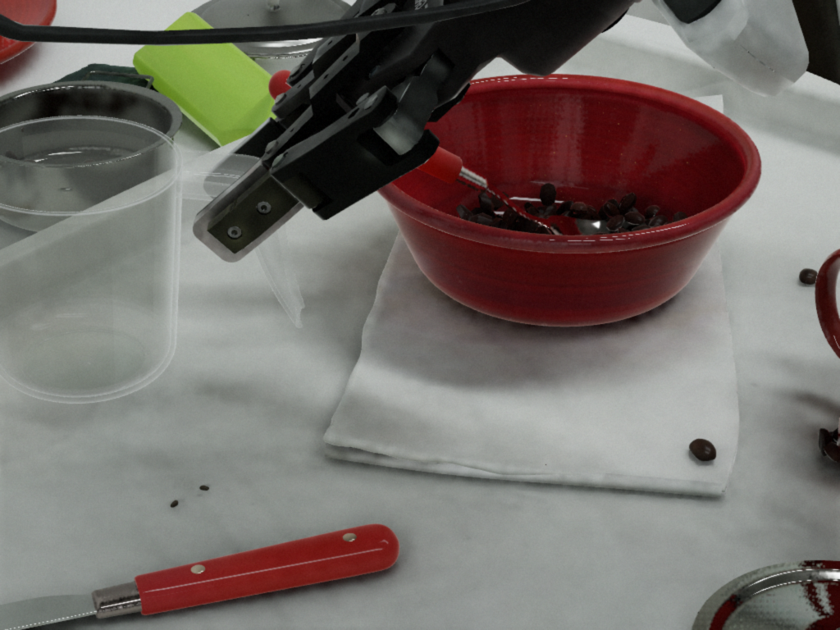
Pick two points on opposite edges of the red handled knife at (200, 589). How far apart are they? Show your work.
Actual span ≈ 1.4 cm
Endpoints: (195, 562), (203, 604)
Span in pixels = √((203 − 195)² + (604 − 562)²) = 43 px
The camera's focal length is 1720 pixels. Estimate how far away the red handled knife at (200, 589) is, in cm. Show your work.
Distance from the camera = focal length × actual span / span in pixels = 1720 × 1.4 / 43 = 56.0 cm
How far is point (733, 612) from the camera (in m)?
0.55
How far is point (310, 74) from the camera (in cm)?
61.9
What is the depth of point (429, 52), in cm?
55.0
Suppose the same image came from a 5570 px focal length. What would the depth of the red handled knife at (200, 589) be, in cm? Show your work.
Distance from the camera = focal length × actual span / span in pixels = 5570 × 1.4 / 43 = 181.3 cm
